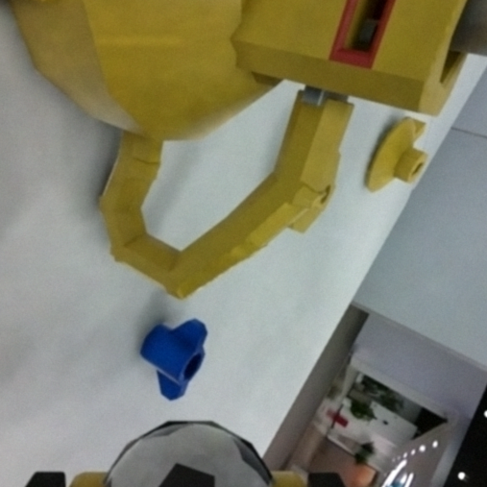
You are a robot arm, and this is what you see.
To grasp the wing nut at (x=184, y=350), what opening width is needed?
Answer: Somewhere near 1.1 in.
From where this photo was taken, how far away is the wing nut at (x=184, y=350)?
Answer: 7.2 in from the camera.
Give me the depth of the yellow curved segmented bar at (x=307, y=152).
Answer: Close to 3.4 in.
